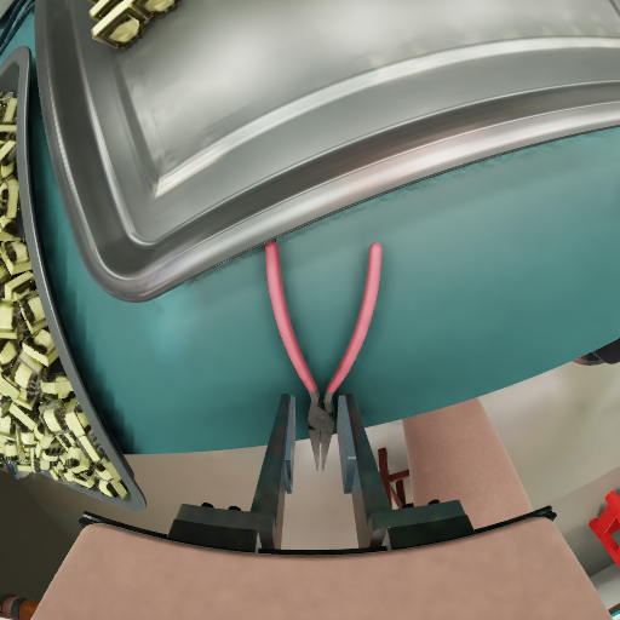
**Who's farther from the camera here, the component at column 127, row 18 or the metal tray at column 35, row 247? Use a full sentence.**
As for the component at column 127, row 18 and the metal tray at column 35, row 247, the farther away is the metal tray.

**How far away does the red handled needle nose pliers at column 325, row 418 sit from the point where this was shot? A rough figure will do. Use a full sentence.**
Along the camera's viewing axis, the red handled needle nose pliers at column 325, row 418 is 15 centimetres out.

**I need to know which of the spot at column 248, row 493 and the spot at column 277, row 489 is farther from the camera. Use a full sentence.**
Out of the spot at column 248, row 493 and the spot at column 277, row 489, the one further from the camera is the spot at column 248, row 493.

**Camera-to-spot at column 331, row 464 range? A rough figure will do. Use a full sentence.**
Measured from the camera, the spot at column 331, row 464 is 109 centimetres away.

